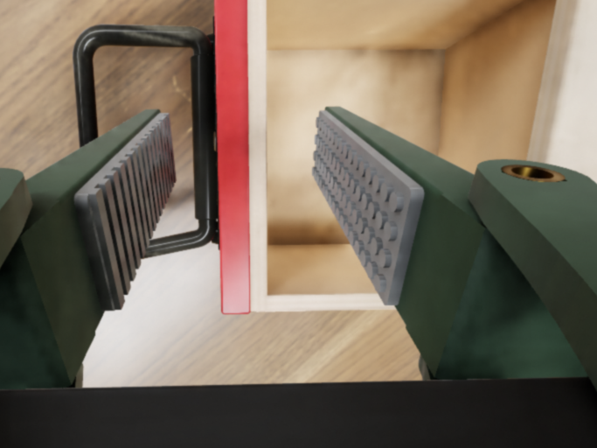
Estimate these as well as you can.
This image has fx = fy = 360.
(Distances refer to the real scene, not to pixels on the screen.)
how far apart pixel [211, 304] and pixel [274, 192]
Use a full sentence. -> Measured in 3D, the distance from pixel [211, 304] to pixel [274, 192] is 7.7 cm.
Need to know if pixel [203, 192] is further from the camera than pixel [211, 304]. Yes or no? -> no
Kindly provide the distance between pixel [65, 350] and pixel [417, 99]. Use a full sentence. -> A string stretched from pixel [65, 350] to pixel [417, 99] would measure 20.4 cm.
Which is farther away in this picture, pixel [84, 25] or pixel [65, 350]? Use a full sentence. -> When pixel [84, 25] and pixel [65, 350] are compared by camera distance, the farther is pixel [84, 25].
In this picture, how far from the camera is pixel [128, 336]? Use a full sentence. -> Pixel [128, 336] lies at roughly 19.8 cm from the camera.
